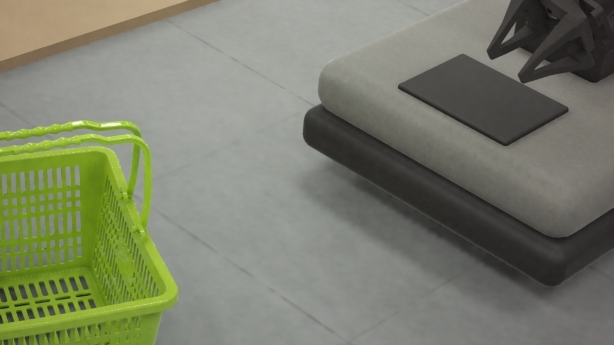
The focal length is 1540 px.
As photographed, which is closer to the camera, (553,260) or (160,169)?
(553,260)

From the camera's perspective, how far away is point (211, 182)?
7.668 feet

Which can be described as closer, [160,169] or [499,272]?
[499,272]

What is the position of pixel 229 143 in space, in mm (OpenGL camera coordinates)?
(-121, 46, -2431)

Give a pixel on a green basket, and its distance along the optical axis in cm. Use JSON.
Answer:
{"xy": [106, 183], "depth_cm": 205.1}

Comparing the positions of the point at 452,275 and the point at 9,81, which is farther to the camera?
the point at 9,81

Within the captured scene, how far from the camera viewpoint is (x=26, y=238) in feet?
6.81

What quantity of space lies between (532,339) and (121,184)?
1.946 feet

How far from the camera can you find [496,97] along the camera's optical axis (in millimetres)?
2205

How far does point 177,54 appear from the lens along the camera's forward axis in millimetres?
2651

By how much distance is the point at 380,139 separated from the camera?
2238 millimetres

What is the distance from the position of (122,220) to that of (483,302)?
52.7cm

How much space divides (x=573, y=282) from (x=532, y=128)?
236 millimetres

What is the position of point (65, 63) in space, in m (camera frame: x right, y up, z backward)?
(-0.407, 0.184, -2.594)

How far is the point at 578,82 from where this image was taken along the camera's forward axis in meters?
2.27

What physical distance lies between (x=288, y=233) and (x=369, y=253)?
0.12 metres

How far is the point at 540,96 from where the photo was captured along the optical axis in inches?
87.40

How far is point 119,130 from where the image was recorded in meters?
2.43
